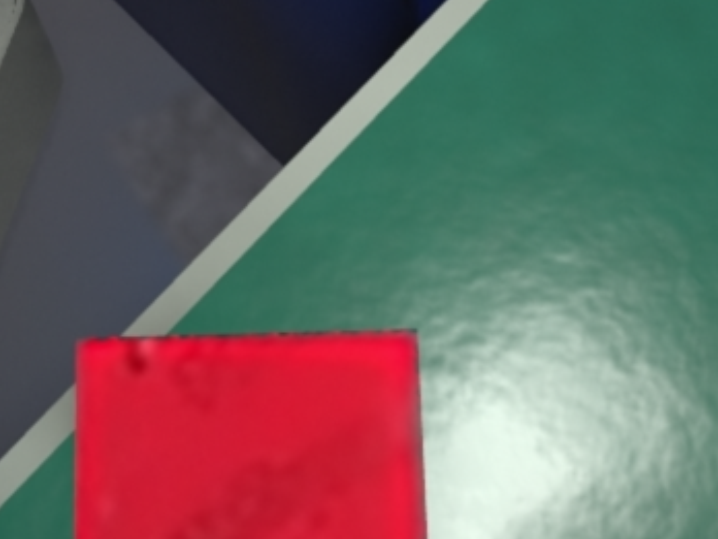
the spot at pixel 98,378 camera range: 14.5 cm
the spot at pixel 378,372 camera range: 15.0 cm
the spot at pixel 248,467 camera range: 14.5 cm
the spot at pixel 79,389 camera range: 14.4 cm
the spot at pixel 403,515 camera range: 14.6 cm
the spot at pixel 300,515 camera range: 14.4 cm
